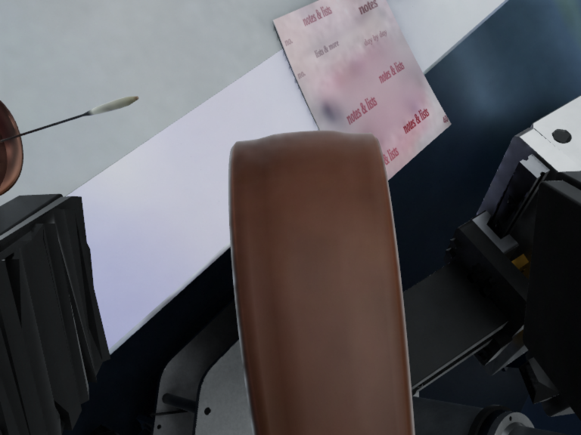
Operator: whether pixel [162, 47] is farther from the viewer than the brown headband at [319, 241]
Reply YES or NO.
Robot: YES
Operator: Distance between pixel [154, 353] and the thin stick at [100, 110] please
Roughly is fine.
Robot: 104 centimeters
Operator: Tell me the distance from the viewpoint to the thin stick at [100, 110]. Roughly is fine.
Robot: 23 centimeters
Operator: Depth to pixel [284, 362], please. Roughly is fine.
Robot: 8 centimeters
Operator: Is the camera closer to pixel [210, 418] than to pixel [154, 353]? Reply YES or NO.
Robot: YES
